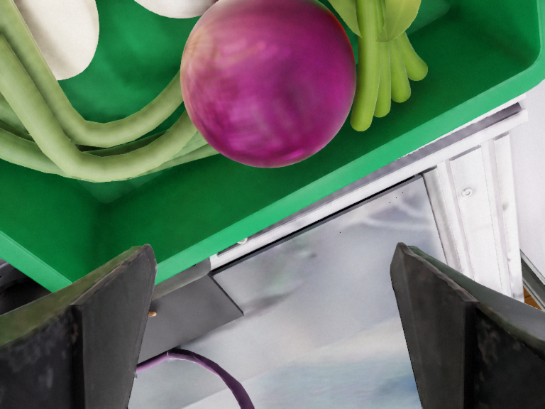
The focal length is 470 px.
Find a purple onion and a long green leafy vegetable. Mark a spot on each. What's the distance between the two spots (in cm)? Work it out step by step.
Purple onion: at (260, 63), depth ~ 14.8 cm
Long green leafy vegetable: at (380, 20), depth ~ 15.9 cm
Difference across the image ~ 4.4 cm
Depth difference = 15.9 - 14.8 = 1.1 cm
Total distance = sqrt(difference across the image**2 + depth difference**2) = sqrt(4.4**2 + 1.1**2) = 4.5 cm
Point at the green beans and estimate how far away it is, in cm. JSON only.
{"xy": [62, 121], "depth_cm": 17.6}
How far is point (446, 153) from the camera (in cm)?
29.5
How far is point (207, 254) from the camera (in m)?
0.220
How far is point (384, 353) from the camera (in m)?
0.433
